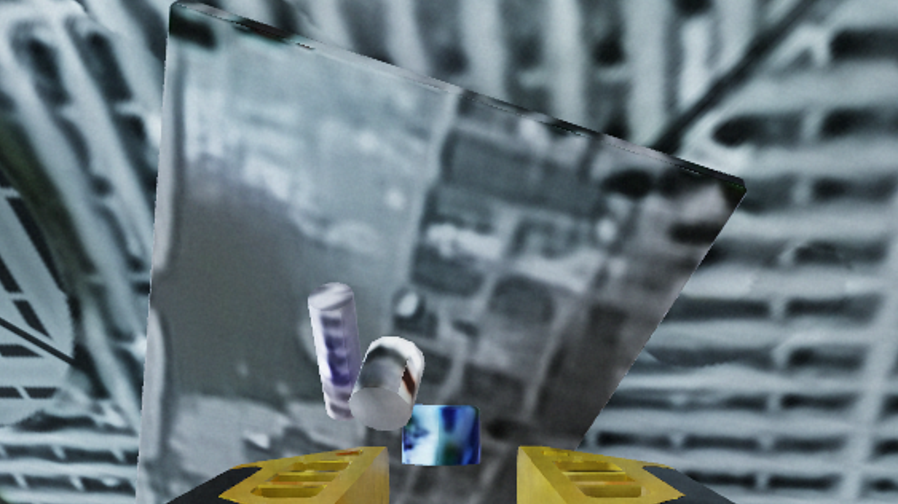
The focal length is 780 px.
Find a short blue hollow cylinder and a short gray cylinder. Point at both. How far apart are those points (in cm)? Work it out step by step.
Short blue hollow cylinder: at (428, 425), depth ≈ 17.2 cm
Short gray cylinder: at (397, 377), depth ≈ 16.9 cm
Offset across the image ≈ 1.3 cm
Depth offset = 17.2 - 16.9 = 0.3 cm
Total distance = √(offset across the image² + depth offset²) = √(1.3² + 0.3²) = 1.3 cm
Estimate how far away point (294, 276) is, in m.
0.17
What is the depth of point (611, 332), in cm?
16.7
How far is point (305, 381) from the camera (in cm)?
19.2
